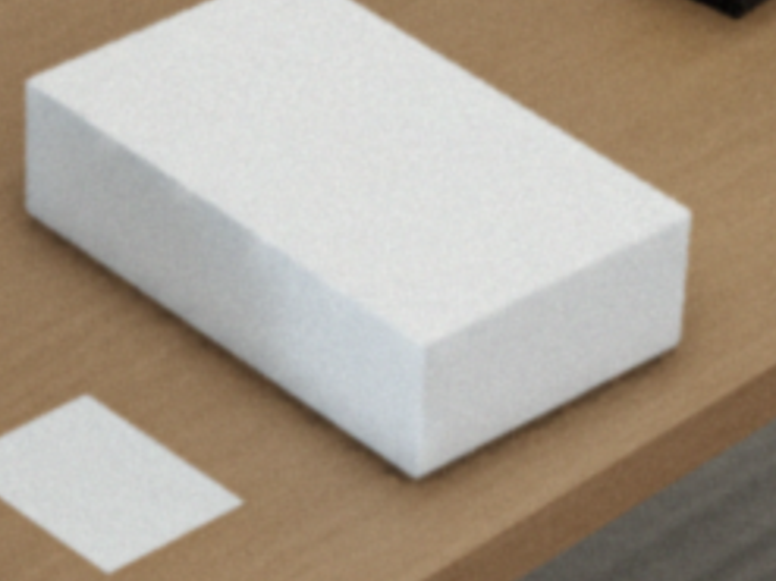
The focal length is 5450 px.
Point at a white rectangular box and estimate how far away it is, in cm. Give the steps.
Location: (488, 249)
Endpoints: (86, 53), (609, 379)
Apparent span = √((609 − 86)² + (379 − 53)²) = 616 px
True span ≈ 28.2 cm
Distance from the camera = focal length × true span ÷ apparent span = 5450 × 28.2 ÷ 616 = 249.5 cm
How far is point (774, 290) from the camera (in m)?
2.458
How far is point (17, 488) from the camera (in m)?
2.306
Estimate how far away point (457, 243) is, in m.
2.337
